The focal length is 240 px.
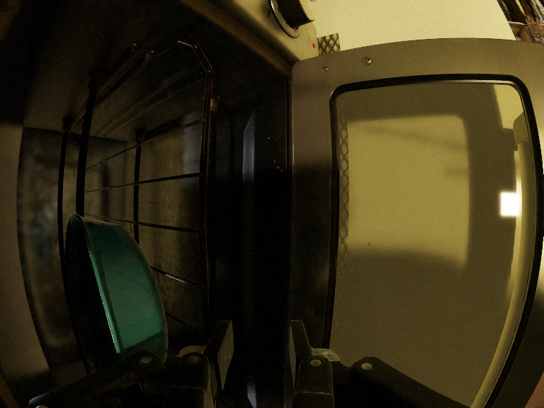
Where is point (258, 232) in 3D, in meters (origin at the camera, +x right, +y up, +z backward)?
(-0.010, -0.021, -0.175)

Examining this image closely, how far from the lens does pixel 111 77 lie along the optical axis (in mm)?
131

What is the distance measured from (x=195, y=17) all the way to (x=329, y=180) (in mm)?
119

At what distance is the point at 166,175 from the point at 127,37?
173mm

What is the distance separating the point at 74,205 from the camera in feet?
0.82

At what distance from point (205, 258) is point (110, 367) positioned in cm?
6.6

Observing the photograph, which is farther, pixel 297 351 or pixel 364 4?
pixel 364 4

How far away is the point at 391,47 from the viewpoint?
118mm

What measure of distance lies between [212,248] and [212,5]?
186 millimetres

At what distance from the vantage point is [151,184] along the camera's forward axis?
272mm

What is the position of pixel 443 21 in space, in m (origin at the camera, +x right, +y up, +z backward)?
(0.167, 0.178, -0.145)

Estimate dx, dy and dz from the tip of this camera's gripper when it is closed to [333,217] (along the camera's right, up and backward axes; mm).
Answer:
(44, 66, -21)

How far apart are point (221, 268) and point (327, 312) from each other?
102 millimetres

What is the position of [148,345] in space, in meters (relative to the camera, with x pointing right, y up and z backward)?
(-0.058, -0.066, -0.090)

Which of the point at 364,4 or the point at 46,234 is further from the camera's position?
the point at 46,234

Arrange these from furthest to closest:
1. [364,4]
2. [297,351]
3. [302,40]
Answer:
1. [364,4]
2. [302,40]
3. [297,351]

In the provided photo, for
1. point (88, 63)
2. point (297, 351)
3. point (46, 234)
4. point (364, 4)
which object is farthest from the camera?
point (46, 234)

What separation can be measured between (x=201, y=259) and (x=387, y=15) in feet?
0.91

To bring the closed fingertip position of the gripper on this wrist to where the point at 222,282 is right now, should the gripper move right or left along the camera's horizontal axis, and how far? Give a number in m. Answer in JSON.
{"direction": "left", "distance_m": 0.037}

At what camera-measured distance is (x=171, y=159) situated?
248mm

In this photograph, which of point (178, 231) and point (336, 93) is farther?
point (178, 231)

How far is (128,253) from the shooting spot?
10.3 cm

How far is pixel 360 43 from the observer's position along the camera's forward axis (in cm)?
19.6

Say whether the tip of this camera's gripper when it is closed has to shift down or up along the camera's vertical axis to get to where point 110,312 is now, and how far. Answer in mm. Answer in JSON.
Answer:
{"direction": "up", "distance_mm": 30}

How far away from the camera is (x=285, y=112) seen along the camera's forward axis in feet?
0.54

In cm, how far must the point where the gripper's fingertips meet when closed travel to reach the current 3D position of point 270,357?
6.8

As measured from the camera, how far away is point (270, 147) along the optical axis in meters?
0.17
